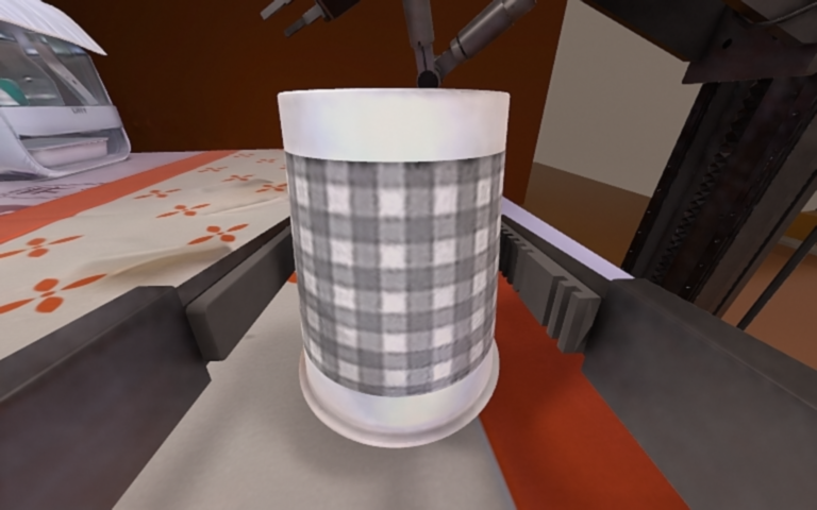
To fit around the grey checked paper cup, the fingers should spread 5.2 cm.
